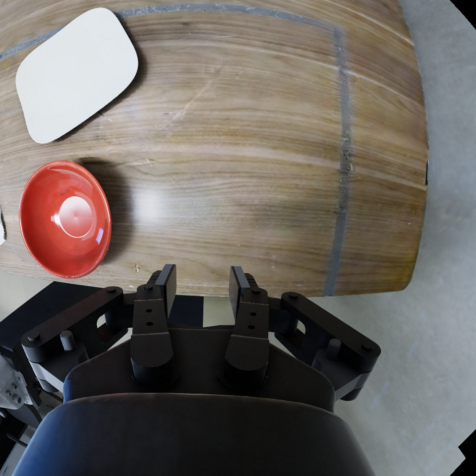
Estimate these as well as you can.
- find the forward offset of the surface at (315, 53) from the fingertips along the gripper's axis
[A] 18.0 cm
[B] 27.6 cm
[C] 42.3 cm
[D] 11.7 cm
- A
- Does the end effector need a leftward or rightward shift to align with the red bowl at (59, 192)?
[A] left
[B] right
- A
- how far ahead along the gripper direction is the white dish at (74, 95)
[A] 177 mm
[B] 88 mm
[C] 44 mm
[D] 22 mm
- A
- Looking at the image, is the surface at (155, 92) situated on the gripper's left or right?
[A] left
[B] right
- A
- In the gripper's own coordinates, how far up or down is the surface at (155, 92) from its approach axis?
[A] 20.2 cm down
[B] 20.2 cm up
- B
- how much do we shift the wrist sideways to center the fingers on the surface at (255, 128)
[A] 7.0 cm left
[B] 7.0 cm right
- B
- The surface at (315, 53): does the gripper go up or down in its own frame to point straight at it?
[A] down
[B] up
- B
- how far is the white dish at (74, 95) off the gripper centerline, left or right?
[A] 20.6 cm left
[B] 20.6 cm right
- A
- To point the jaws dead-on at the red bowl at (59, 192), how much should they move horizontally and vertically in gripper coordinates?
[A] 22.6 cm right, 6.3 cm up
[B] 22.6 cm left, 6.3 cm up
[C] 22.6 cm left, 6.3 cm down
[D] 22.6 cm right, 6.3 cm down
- B
